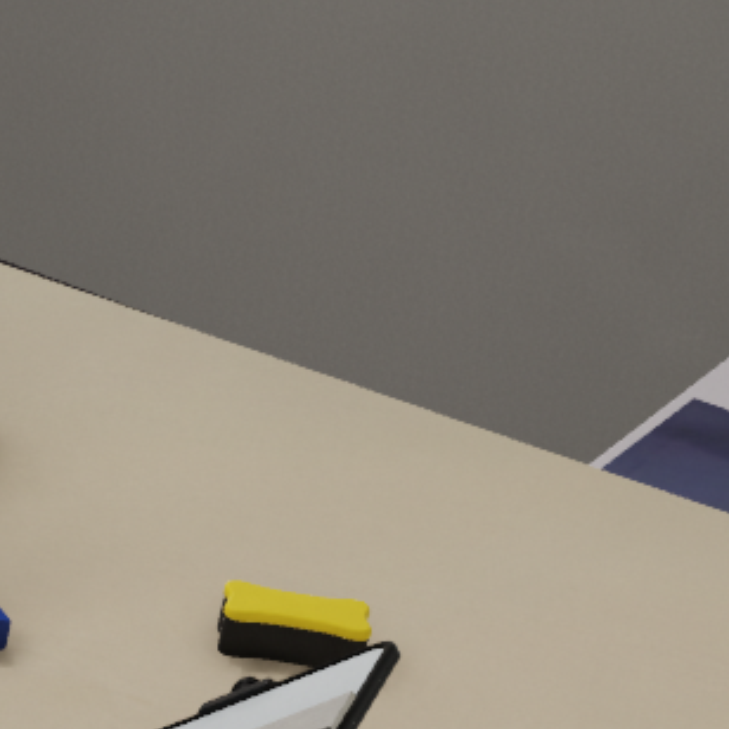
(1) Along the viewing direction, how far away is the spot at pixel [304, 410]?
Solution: around 2.41 m
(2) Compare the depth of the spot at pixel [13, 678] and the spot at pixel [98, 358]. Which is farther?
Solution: the spot at pixel [98, 358]
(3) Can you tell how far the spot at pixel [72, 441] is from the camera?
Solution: around 2.32 m
